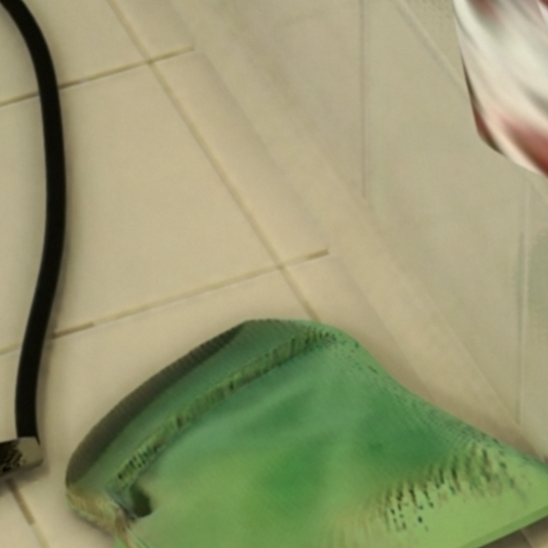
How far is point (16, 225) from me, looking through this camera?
It's 1.25 meters away.
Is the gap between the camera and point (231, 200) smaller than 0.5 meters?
No.
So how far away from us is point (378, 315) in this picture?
Point (378, 315) sits about 1.22 meters away.
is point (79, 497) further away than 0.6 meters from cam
Yes.
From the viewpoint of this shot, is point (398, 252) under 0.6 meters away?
No.
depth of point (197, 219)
The depth is 1.25 meters.
